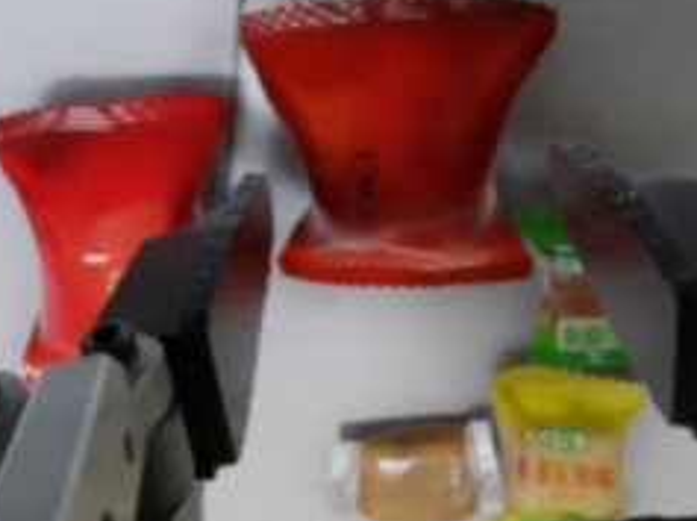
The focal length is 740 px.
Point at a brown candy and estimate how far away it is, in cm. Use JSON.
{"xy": [436, 493], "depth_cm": 15.9}
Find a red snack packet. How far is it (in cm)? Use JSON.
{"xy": [377, 216], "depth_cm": 11.9}
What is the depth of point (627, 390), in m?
0.155
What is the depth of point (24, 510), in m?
0.047
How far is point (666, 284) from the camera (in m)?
0.079
